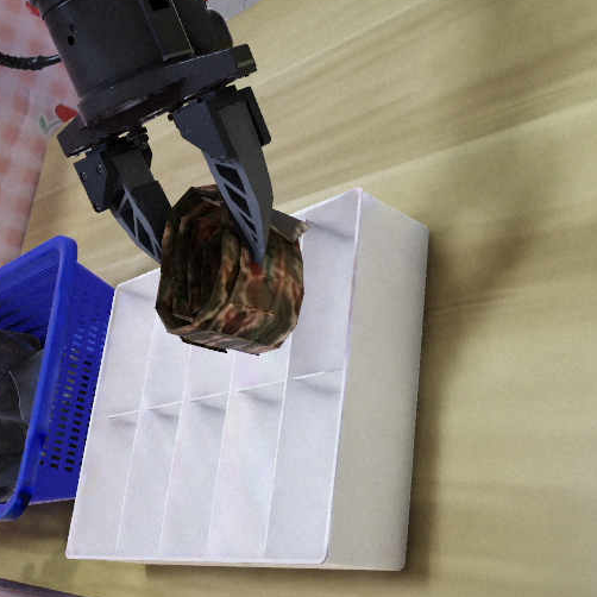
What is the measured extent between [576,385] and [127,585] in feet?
1.539

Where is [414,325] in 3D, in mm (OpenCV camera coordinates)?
(78, 18, 607)

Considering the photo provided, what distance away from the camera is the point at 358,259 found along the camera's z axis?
57.8 centimetres

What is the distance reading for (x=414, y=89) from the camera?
2.308 feet

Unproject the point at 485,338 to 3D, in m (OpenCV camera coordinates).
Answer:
(0.118, 0.025, 0.568)

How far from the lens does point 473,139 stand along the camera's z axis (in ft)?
2.082

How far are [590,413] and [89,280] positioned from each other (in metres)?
0.540

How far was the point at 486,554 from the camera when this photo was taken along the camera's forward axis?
1.690 ft

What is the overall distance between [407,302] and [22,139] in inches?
33.17

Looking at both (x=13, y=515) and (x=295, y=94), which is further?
(x=295, y=94)

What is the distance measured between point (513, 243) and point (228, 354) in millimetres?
259

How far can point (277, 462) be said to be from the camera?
584 millimetres

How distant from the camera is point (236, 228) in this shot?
0.508 metres

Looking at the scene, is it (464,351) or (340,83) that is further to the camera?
(340,83)

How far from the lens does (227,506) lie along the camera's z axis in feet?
2.062

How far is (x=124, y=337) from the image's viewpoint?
0.817 m

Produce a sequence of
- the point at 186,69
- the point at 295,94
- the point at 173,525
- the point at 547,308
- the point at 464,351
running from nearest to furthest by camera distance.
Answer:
the point at 186,69, the point at 547,308, the point at 464,351, the point at 173,525, the point at 295,94
